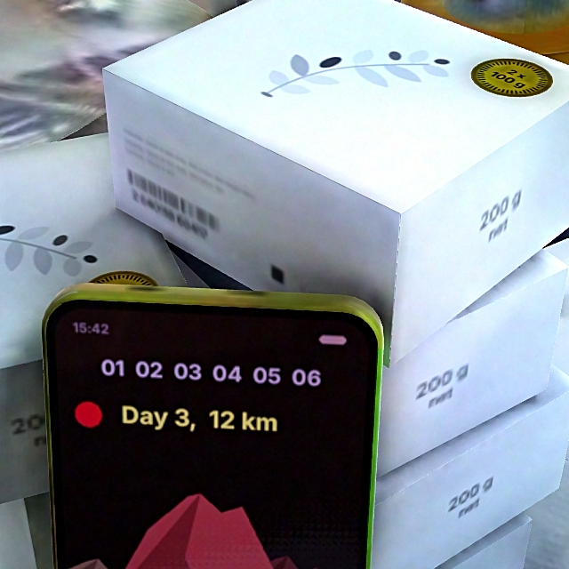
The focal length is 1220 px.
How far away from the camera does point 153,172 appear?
0.335 meters

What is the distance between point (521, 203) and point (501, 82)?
0.033 m

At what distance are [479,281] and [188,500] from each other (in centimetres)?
9.5

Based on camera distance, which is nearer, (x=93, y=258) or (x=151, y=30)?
(x=93, y=258)

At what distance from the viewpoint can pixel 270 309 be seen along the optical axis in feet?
0.935

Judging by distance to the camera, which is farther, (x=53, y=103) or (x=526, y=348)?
(x=53, y=103)

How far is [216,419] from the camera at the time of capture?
296 millimetres

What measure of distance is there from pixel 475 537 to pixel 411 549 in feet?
0.103

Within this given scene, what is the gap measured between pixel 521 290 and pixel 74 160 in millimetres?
142

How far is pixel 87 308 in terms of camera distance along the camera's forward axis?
0.288m

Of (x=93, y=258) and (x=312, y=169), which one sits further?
(x=93, y=258)

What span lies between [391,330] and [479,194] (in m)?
0.040

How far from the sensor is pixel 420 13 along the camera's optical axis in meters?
0.357

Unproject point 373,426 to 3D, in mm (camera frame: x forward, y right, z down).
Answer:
(293, 21, 34)

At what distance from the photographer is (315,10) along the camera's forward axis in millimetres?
359

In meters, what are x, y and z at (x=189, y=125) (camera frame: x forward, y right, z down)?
(0.314, -0.024, -0.041)

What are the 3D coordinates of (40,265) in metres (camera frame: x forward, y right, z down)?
(0.334, -0.067, -0.005)

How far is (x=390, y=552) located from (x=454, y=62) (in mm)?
141

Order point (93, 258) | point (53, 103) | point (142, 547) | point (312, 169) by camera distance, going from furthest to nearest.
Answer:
point (53, 103)
point (93, 258)
point (142, 547)
point (312, 169)

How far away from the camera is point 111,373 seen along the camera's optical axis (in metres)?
0.294

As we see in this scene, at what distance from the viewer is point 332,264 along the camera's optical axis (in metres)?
0.300

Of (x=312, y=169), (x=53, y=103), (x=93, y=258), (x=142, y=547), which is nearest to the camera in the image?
(x=312, y=169)

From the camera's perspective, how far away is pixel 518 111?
312 mm
